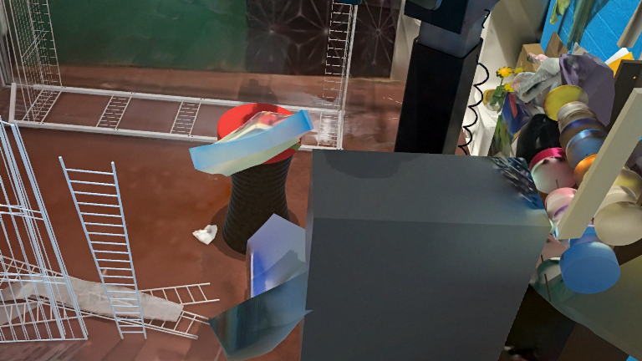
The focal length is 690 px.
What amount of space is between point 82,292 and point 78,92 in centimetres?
114.8

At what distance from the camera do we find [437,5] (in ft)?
5.231

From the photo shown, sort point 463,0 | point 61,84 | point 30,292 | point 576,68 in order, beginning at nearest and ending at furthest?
point 463,0 < point 576,68 < point 30,292 < point 61,84

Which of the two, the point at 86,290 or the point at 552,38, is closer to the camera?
the point at 86,290

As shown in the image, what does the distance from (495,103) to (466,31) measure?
84.7cm

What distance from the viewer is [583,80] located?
1908 mm

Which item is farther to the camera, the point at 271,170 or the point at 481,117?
the point at 481,117

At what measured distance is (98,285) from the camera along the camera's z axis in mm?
2130

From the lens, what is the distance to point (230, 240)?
232.2cm

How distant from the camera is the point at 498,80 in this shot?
2.711 meters

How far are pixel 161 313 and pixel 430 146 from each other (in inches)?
37.55

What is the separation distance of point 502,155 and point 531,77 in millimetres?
300

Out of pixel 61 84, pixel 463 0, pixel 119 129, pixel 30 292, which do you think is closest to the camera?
pixel 463 0

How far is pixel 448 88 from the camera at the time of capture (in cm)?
193.8

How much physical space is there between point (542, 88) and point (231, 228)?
1099 millimetres

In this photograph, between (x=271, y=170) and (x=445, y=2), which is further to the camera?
(x=271, y=170)

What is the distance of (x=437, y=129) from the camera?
2.034 m

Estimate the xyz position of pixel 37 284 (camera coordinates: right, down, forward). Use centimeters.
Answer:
(-87.3, 32.0, 211.6)

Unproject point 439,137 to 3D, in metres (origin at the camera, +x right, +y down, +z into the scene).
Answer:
(0.352, -0.128, 2.046)

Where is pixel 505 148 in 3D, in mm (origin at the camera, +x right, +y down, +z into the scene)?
(644, -112, 2402)

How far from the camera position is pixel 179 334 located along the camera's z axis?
2.021 meters

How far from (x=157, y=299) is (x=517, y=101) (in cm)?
134.9

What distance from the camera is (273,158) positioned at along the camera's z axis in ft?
6.693
